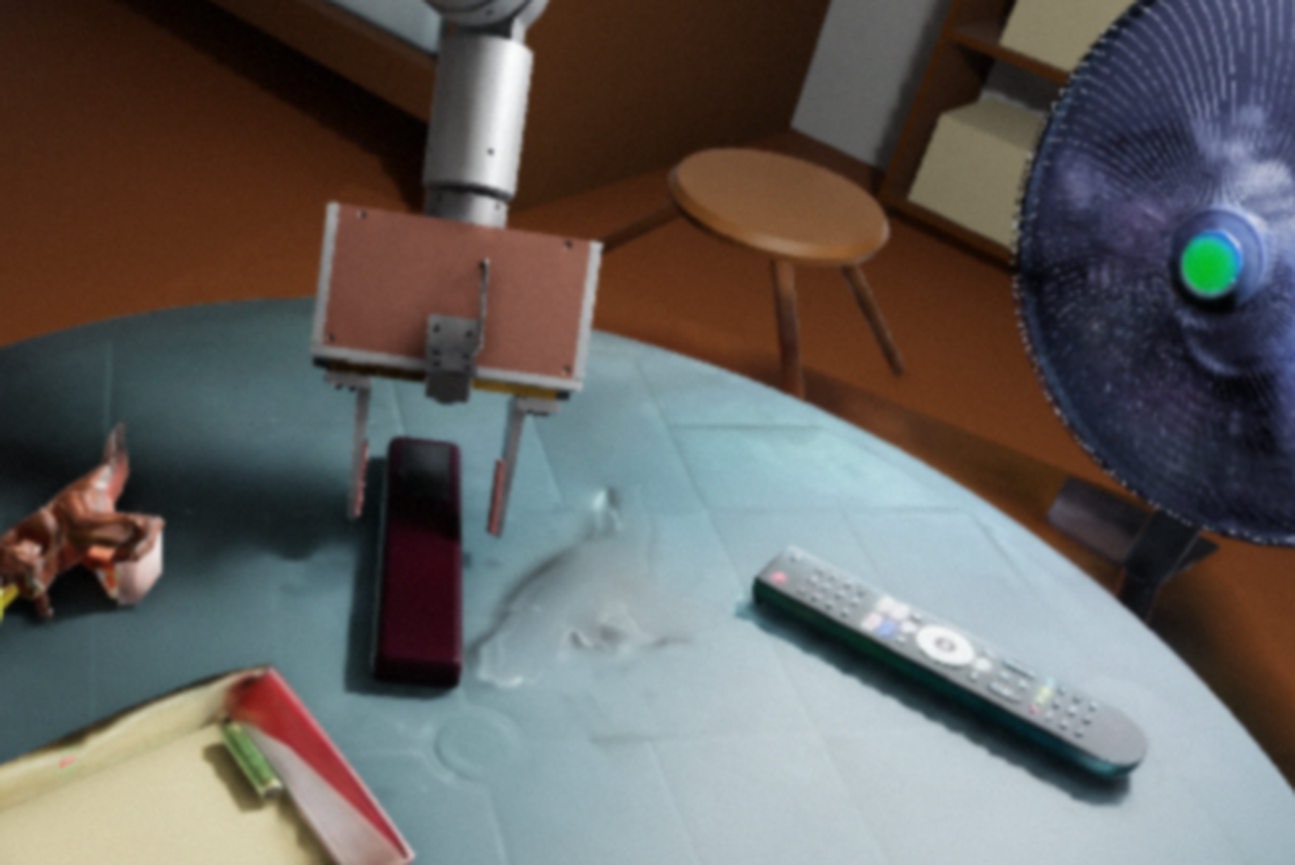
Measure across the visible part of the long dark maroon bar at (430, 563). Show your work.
Real span: about 4.6 cm
Edge pixels: (378, 563), (461, 563)
Apparent span = 461 - 378 = 83 px
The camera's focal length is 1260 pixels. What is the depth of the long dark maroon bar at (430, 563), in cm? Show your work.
Depth = focal length * real span / apparent span = 1260 * 4.6 / 83 = 69.8 cm
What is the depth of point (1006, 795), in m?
0.659
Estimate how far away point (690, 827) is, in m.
0.611
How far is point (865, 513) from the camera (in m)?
0.837
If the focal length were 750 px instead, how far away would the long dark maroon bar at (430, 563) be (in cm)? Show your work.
Depth = focal length * real span / apparent span = 750 * 4.6 / 83 = 41.6 cm
